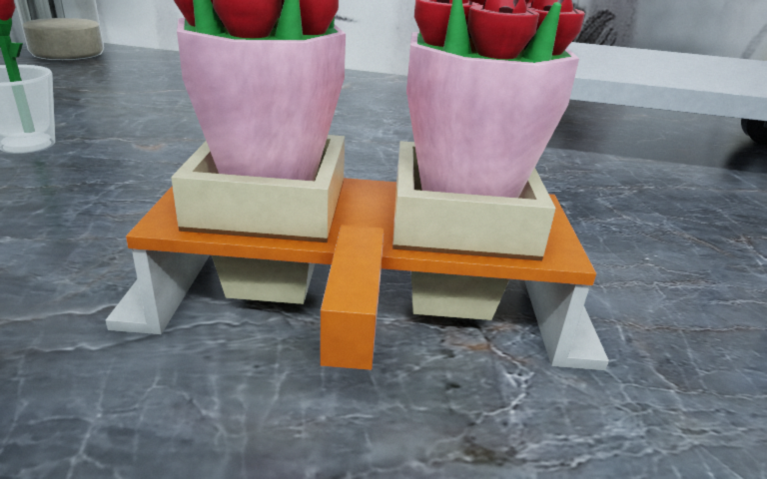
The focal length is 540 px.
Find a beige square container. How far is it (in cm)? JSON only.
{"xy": [308, 208], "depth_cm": 17.5}
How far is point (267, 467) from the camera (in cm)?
15.6
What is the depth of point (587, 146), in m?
0.413
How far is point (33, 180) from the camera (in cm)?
30.3
